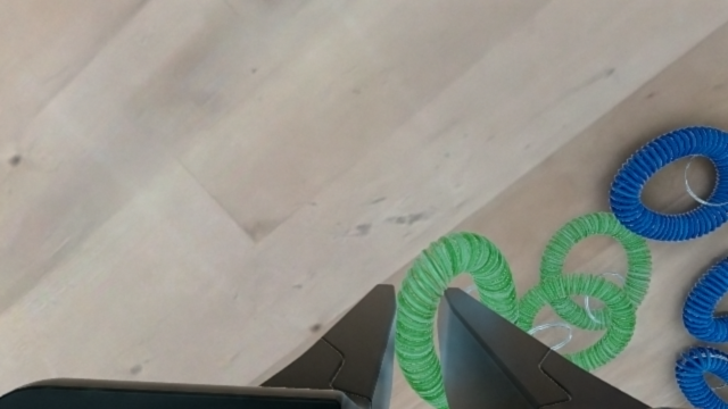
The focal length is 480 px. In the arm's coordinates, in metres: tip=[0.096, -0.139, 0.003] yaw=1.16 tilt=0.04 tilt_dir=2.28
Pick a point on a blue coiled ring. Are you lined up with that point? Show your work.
Blue coiled ring: pixel (698, 220)
Spot straight below the gripper: (394, 206)
Gap right in the image ≈ 0.116 m
Gap up in the image ≈ 0.001 m
Image right, in the arm's axes = (cos(yaw), sin(yaw)) = (cos(1.16), sin(1.16)) = (0.399, 0.917)
Image up, in the arm's axes = (-sin(yaw), cos(yaw)) = (-0.917, 0.399)
Move = gap right × image right + gap up × image up = 0.116 × (0.399, 0.917) + 0.001 × (-0.917, 0.399) = (0.045, 0.107) m
Target = tip + move = (0.096, -0.139) + (0.045, 0.107) = (0.141, -0.032) m
Distance to move = √(0.045² + 0.107²) = 0.116 m
Lined up (within 0.02 m)? 0.116 ≥ 0.02, so no
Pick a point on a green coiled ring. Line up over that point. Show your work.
Green coiled ring: pixel (621, 314)
Spot straight below the gripper: (394, 206)
Gap right in the image ≈ 0.088 m
Gap up in the image ≈ -0.035 m
Image right, in the arm's axes = (cos(yaw), sin(yaw)) = (cos(1.16), sin(1.16)) = (0.399, 0.917)
Image up, in the arm's axes = (-sin(yaw), cos(yaw)) = (-0.917, 0.399)
Move = gap right × image right + gap up × image up = 0.088 × (0.399, 0.917) + (-0.035) × (-0.917, 0.399) = (0.067, 0.067) m
Target = tip + move = (0.096, -0.139) + (0.067, 0.067) = (0.163, -0.072) m
Distance to move = √(0.067² + 0.067²) = 0.095 m
Lined up to begin with (within 0.02 m)? 0.095 ≥ 0.02, so no
